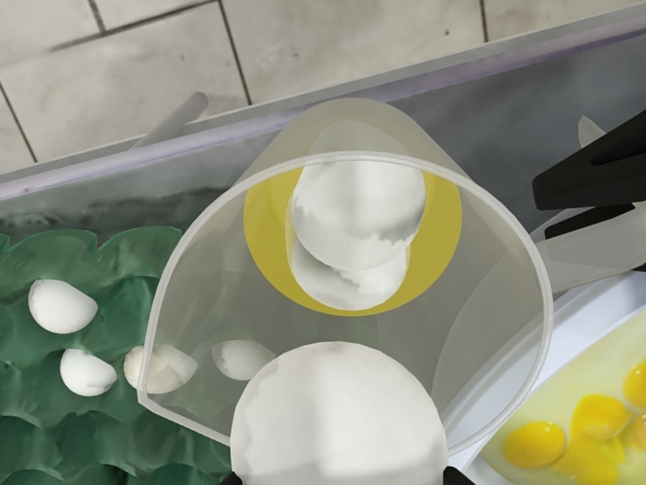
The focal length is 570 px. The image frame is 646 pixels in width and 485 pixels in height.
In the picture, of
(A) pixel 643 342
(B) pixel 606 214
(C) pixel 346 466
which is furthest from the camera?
(A) pixel 643 342

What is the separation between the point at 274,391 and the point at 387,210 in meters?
0.069

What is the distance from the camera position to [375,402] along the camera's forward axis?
0.317 ft

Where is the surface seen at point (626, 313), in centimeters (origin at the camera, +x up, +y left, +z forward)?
(-2.5, -10.7, 20.2)

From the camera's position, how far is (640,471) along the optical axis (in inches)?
17.15

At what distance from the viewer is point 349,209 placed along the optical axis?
153 millimetres

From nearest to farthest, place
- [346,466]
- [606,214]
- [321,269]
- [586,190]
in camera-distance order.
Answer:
[346,466] < [586,190] < [606,214] < [321,269]

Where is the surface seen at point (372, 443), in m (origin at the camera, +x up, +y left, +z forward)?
(-0.033, -0.008, 0.092)

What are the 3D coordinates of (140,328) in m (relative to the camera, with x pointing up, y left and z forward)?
(-0.053, 0.113, 0.345)

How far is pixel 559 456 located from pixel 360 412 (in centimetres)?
40.0

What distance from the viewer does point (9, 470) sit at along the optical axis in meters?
0.374

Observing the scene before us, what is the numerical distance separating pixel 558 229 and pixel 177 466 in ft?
1.157

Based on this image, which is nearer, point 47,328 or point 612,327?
point 612,327

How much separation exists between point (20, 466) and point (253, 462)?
14.26 inches

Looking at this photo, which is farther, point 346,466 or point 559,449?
point 559,449

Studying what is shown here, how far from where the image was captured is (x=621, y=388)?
1.320 feet

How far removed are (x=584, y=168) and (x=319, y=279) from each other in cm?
9.1

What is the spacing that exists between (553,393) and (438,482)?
34.5 cm

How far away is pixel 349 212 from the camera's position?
0.502ft

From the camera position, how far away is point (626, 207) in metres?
0.156

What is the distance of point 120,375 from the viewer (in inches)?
13.66

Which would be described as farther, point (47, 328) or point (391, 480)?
point (47, 328)

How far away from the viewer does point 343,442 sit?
91mm
